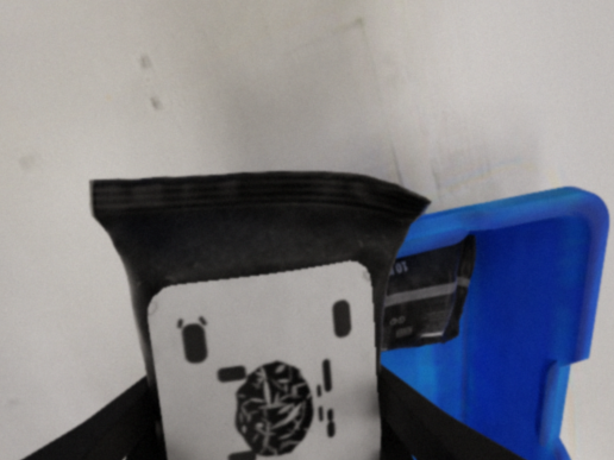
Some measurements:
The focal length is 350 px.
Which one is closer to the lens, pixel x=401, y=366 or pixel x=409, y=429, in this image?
Pixel x=409, y=429, I think.
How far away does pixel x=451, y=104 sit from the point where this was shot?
That's 251 millimeters.
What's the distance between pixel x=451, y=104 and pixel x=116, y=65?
Estimated: 206 millimeters.
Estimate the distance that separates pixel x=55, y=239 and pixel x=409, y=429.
That's roughly 216 millimeters.
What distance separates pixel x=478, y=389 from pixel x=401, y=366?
Close to 74 millimeters.
